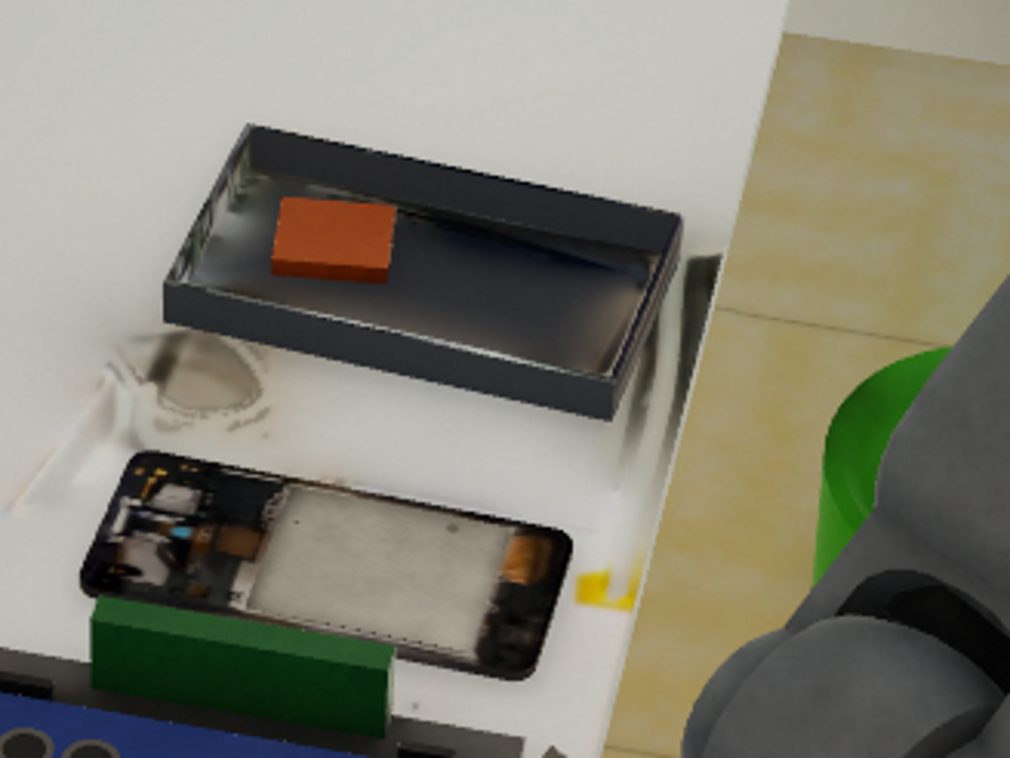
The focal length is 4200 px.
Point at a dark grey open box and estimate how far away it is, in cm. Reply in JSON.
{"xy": [534, 272], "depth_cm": 159.6}
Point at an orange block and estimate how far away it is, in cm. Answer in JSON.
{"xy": [321, 229], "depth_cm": 159.6}
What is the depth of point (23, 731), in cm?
135.8
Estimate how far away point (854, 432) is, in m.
2.454
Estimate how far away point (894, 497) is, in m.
1.193
